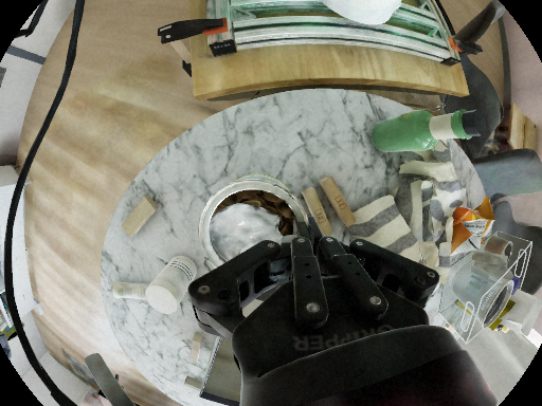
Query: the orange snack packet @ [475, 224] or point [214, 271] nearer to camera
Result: Point [214, 271].
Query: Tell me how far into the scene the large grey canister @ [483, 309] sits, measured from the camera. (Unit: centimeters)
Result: 21.5 cm.
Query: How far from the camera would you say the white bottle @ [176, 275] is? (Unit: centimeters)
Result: 25.0 cm.
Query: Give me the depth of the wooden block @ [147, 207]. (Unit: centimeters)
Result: 27.4 cm.
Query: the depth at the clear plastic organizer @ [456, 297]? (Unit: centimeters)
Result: 28.7 cm.
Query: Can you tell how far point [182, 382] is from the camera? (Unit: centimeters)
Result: 37.7 cm.
